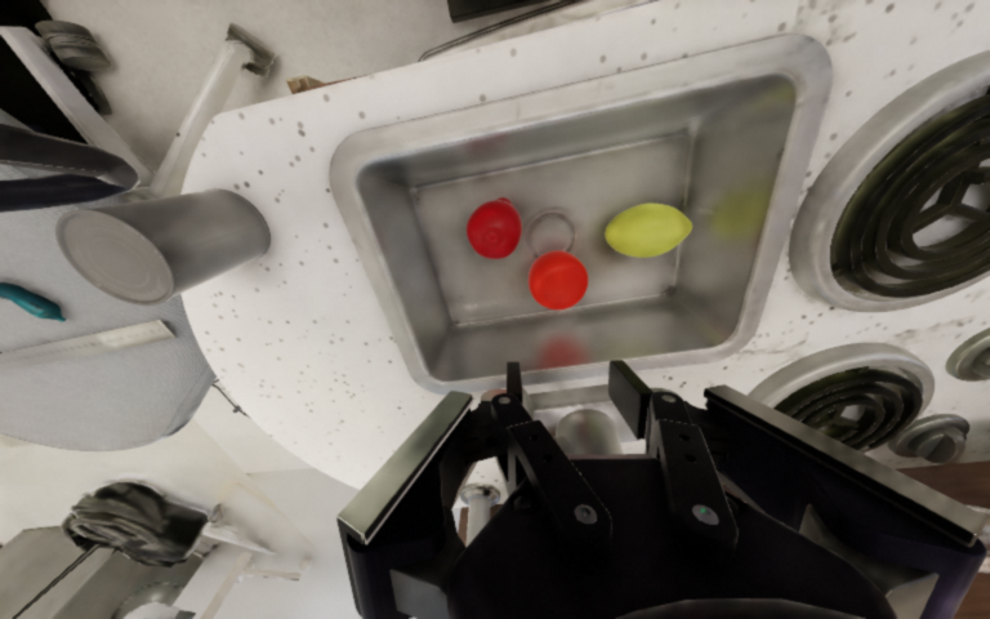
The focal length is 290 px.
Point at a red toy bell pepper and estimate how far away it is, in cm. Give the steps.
Position in the image: (489, 231)
Edges: (482, 203), (507, 255)
Apparent size = √((507 − 482)² + (255 − 203)²) = 58 px
Actual size ≈ 3.9 cm
Depth = focal length × actual size / apparent size = 290 × 3.9 / 58 = 19.5 cm
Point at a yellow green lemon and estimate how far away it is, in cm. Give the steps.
Position in the image: (649, 240)
Edges: (648, 203), (648, 257)
Apparent size = 257 − 203 = 54 px
Actual size ≈ 3.8 cm
Depth = focal length × actual size / apparent size = 290 × 3.8 / 54 = 20.4 cm
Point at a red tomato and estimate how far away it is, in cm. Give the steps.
Position in the image: (551, 275)
Edges: (528, 279), (587, 279)
Apparent size = 587 − 528 = 59 px
Actual size ≈ 4.5 cm
Depth = focal length × actual size / apparent size = 290 × 4.5 / 59 = 22.1 cm
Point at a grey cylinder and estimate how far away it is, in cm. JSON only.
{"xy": [121, 249], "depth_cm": 12.0}
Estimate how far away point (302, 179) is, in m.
0.163
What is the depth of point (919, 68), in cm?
13.5
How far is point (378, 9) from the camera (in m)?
0.541
